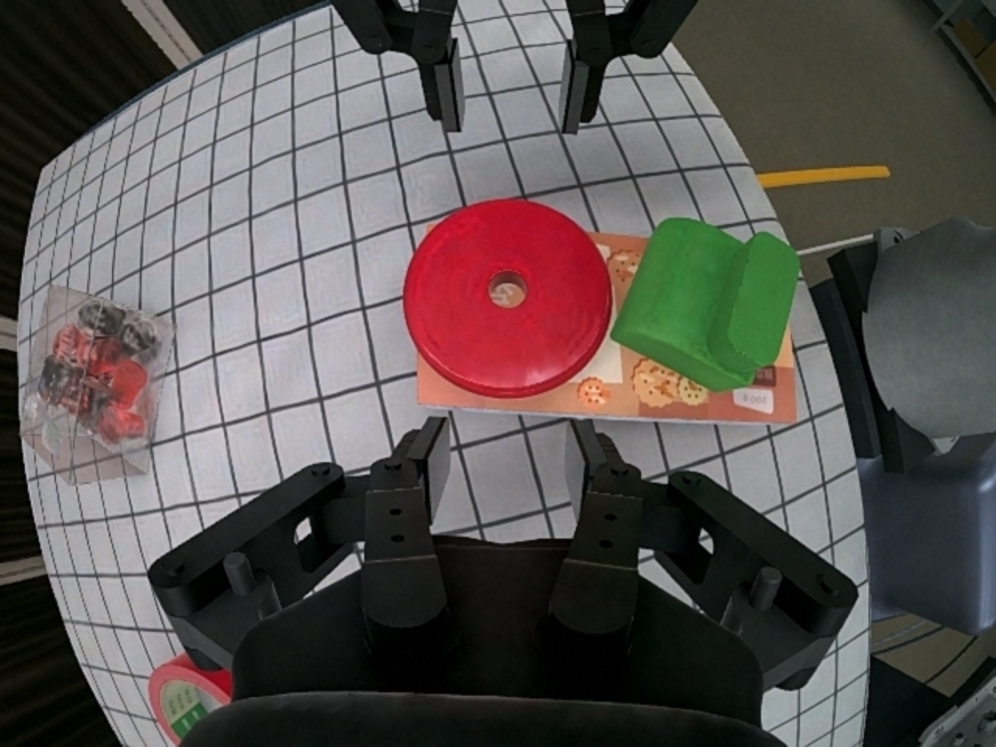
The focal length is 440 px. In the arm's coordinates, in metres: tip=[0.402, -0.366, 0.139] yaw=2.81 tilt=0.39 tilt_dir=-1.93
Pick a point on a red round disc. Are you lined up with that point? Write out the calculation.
Red round disc: at (464, 252)
Going straight down, the gripper lands at: (507, 442)
Error right in the image ≈ -0.021 m
Error up in the image ≈ 0.087 m
Image right, in the arm's axes = (cos(yaw), sin(yaw)) = (cos(2.81), sin(2.81)) = (-0.946, 0.326)
Image up, in the arm's axes = (-sin(yaw), cos(yaw)) = (-0.326, -0.946)
Move = error right × image right + error up × image up = -0.021 × (-0.946, 0.326) + 0.087 × (-0.326, -0.946) = (-0.008, -0.089) m
Target = tip + move = (0.402, -0.366) + (-0.008, -0.089) = (0.394, -0.455) m
Length of the move = √((-0.008)² + (-0.089)²) = 0.089 m
Lined up (within 0.02 m)? 0.089 ≥ 0.02, so no
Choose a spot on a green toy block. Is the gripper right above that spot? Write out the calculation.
Green toy block: at (694, 329)
Going straight down, the gripper lands at: (507, 442)
Error right in the image ≈ 0.079 m
Error up in the image ≈ 0.049 m
Image right, in the arm's axes = (cos(yaw), sin(yaw)) = (cos(2.81), sin(2.81)) = (-0.946, 0.326)
Image up, in the arm's axes = (-sin(yaw), cos(yaw)) = (-0.326, -0.946)
Move = error right × image right + error up × image up = 0.079 × (-0.946, 0.326) + 0.049 × (-0.326, -0.946) = (-0.091, -0.021) m
Target = tip + move = (0.402, -0.366) + (-0.091, -0.021) = (0.311, -0.387) m
Length of the move = √((-0.091)² + (-0.021)²) = 0.093 m
Lined up (within 0.02 m)? 0.093 ≥ 0.02, so no
